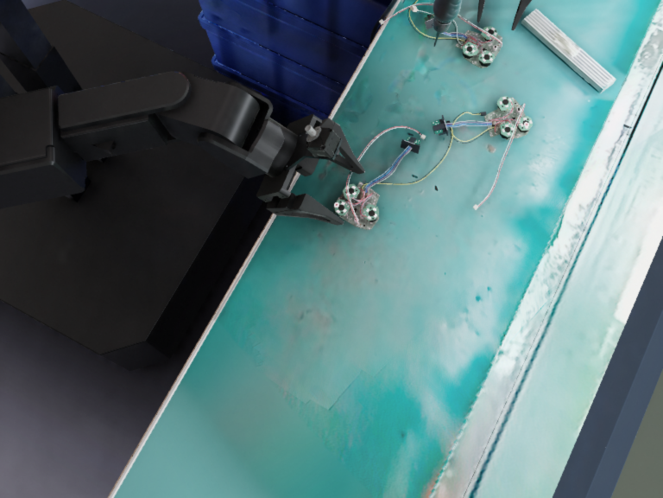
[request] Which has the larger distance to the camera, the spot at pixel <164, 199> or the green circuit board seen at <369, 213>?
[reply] spot at pixel <164, 199>
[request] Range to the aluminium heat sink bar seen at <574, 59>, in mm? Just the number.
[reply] 987
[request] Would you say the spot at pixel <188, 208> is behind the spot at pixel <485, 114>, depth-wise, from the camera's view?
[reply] Yes.
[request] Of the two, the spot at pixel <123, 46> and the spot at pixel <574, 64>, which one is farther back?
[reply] spot at pixel <123, 46>
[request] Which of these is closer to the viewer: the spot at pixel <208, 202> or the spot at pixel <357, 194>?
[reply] spot at pixel <357, 194>
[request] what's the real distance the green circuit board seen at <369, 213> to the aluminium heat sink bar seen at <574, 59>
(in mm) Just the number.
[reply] 342
